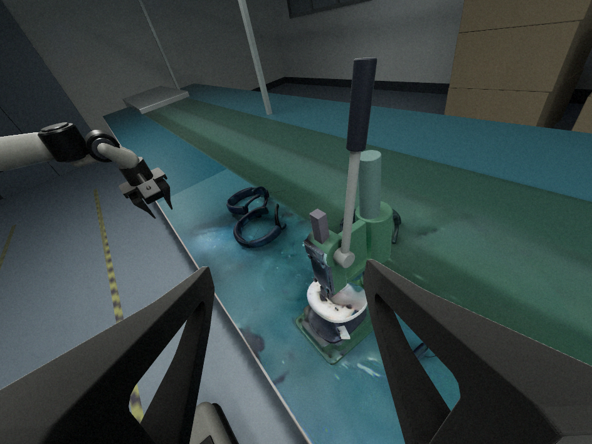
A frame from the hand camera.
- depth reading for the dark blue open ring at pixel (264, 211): 85.9 centimeters
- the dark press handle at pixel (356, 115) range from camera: 28.1 centimeters
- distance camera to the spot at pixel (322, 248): 39.0 centimeters
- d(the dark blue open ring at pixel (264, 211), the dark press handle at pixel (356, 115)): 60.7 centimeters
